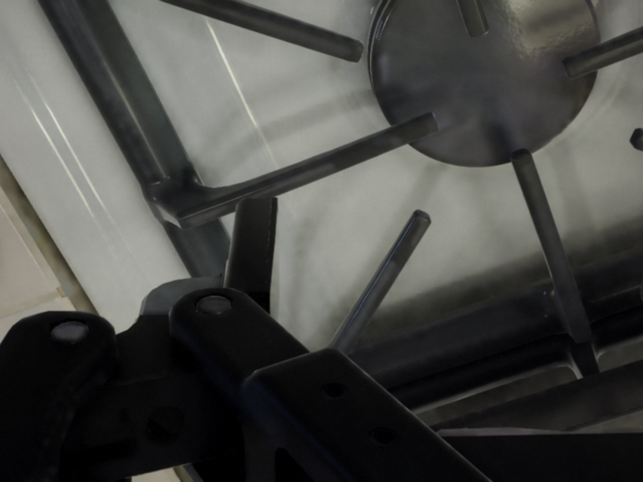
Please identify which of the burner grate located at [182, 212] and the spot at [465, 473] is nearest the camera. spot at [465, 473]
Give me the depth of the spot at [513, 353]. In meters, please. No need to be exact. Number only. 0.38
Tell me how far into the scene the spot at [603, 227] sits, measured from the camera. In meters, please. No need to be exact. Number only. 0.39
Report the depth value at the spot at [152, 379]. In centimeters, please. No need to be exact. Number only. 12
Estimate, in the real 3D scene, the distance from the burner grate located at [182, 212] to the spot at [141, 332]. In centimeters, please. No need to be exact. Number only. 20
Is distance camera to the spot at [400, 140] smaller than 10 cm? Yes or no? No.
